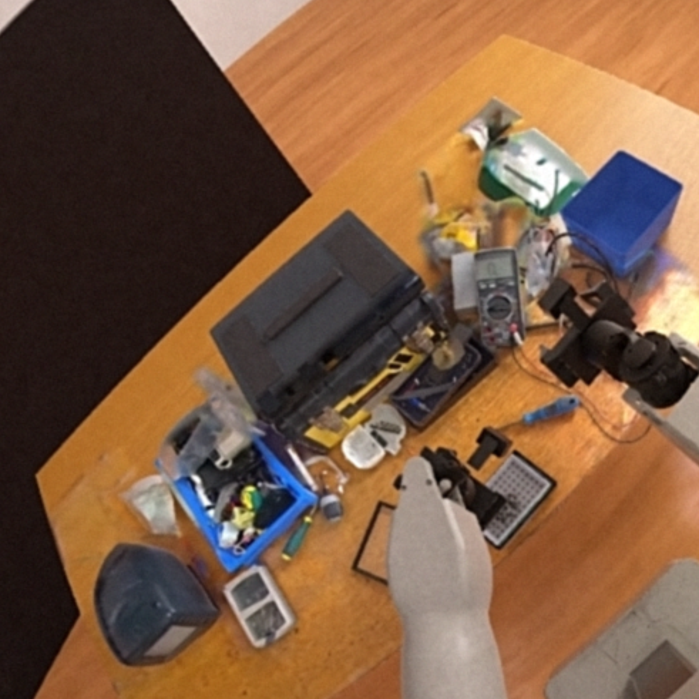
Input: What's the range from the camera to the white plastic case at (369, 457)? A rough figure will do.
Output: I'd say 39 inches.
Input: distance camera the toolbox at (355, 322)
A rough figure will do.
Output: Somewhere near 34 inches.
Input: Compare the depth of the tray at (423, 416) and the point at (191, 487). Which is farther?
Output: The point at (191, 487), it's more distant.
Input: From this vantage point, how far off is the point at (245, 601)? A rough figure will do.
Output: It's 37 inches away.
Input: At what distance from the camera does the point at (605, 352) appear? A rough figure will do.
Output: It's about 22 inches away.
